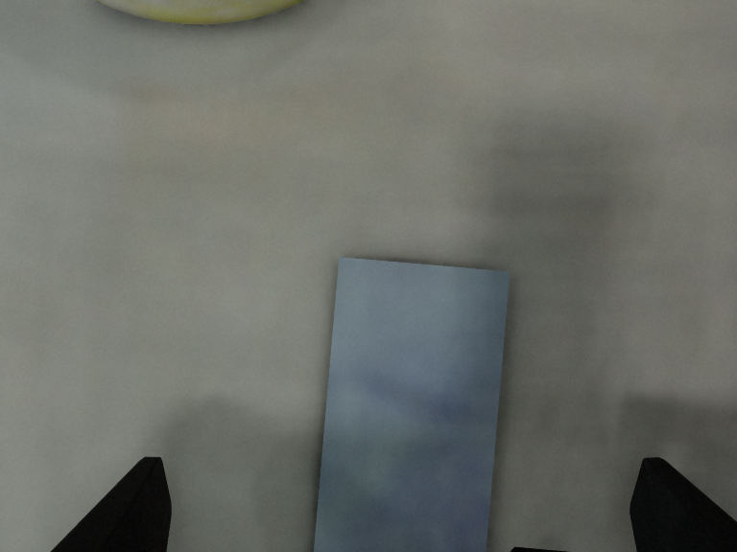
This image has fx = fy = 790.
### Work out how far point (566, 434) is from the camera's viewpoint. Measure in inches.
6.3 inches

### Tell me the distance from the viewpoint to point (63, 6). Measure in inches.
6.3 inches

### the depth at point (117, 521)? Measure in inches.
4.4 inches

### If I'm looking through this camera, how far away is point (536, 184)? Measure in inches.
6.3 inches

